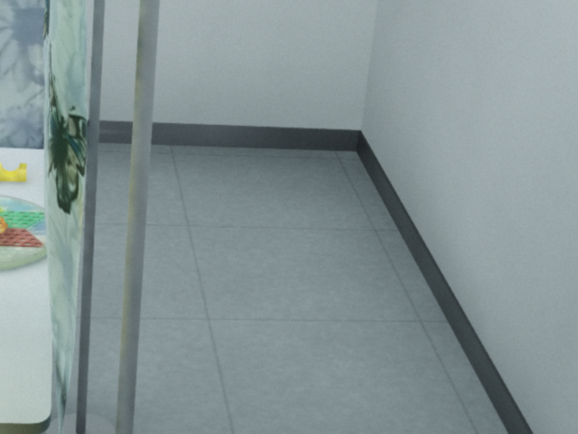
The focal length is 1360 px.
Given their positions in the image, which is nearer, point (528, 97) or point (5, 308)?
point (5, 308)

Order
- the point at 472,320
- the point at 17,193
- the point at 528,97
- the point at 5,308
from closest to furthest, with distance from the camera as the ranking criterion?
the point at 5,308 < the point at 17,193 < the point at 528,97 < the point at 472,320

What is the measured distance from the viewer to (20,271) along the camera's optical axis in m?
2.24

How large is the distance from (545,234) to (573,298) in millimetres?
227

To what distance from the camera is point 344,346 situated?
365.7cm

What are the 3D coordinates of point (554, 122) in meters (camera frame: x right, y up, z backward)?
(0.608, 0.217, -3.125)

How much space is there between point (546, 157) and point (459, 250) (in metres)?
0.68

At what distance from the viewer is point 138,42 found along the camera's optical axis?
1.51 meters

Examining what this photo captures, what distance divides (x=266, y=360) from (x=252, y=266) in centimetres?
54.7

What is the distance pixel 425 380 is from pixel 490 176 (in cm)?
55.5

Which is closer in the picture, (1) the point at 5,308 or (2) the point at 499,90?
(1) the point at 5,308

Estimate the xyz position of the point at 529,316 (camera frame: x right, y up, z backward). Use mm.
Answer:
(574, -236, -3247)

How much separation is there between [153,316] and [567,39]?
136.2 cm

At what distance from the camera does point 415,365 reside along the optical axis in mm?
3602

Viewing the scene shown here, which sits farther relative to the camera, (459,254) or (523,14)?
(459,254)

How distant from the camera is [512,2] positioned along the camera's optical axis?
3.42 metres

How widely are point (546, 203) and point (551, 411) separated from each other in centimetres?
47.7

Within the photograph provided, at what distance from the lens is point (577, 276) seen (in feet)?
9.74

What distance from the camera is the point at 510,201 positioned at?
3395mm

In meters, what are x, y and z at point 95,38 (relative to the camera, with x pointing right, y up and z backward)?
(-0.392, 0.360, -2.749)

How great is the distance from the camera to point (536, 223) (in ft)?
10.57

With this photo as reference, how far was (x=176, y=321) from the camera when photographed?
3692 millimetres

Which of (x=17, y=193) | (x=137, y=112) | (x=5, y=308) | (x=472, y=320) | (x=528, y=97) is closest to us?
(x=137, y=112)
